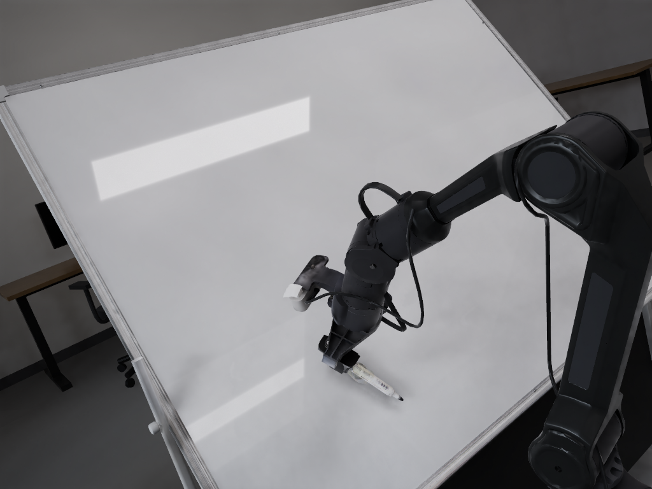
Looking at this photo, what's the depth of the whiteboard marker at x=361, y=377? Give it in inches. Tell me briefly.
=> Estimated at 36.0 inches.
Looking at this photo, what's the depth of pixel x=490, y=311? Give it in inches. Tell me briefly.
=> Estimated at 42.6 inches.
Looking at this photo, what's the depth of pixel x=225, y=252? Give it in inches. Tell me briefly.
=> Estimated at 37.4 inches.
Looking at this photo, what's the depth of pixel x=487, y=482? Give it in inches. Tell me briefly.
=> Estimated at 46.0 inches.
